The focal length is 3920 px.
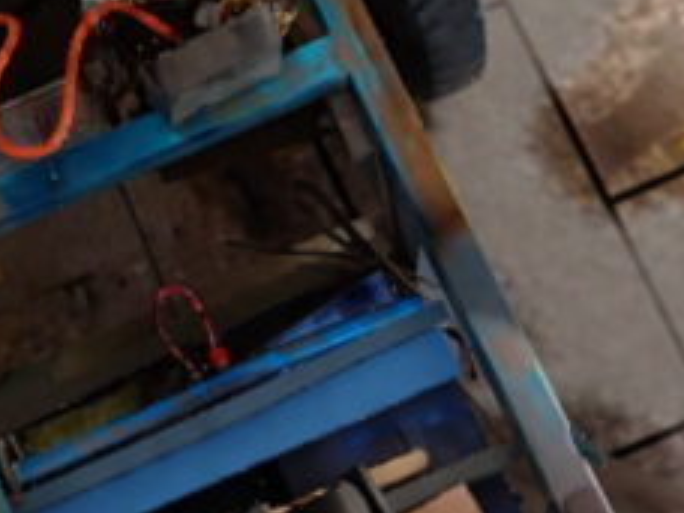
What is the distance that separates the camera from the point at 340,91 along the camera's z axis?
4577 millimetres

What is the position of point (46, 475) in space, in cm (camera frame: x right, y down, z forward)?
(-33.0, 24.5, 438.0)

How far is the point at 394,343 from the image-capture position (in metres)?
4.396

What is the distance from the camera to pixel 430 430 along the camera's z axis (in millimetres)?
4400

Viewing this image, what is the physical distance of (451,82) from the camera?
469.7 cm

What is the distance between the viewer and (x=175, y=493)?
4.356 m

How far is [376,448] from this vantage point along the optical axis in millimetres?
4390

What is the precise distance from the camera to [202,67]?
4.305 meters

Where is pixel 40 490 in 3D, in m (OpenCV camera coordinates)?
(-0.334, 0.259, 4.343)

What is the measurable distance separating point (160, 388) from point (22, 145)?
1.030ft

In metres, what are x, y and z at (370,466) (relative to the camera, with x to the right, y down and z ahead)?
(0.032, 0.235, 4.383)

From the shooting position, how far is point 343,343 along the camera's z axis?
4.418 m

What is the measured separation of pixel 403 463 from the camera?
172.05 inches
